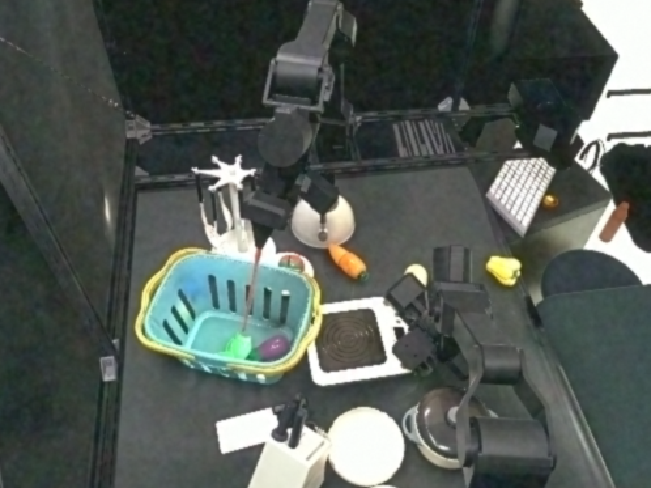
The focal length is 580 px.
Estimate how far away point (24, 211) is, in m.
0.653
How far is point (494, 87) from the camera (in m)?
1.426
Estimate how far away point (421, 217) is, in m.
1.203
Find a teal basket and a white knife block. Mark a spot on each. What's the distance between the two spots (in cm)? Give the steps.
Teal basket: at (194, 280), depth ≈ 97.5 cm
White knife block: at (297, 483), depth ≈ 74.7 cm
Offset in the image plane ≈ 31.9 cm
Depth offset = 97.5 - 74.7 = 22.8 cm
Distance = √(offset in the image plane² + depth offset²) = √(31.9² + 22.8²) = 39.2 cm
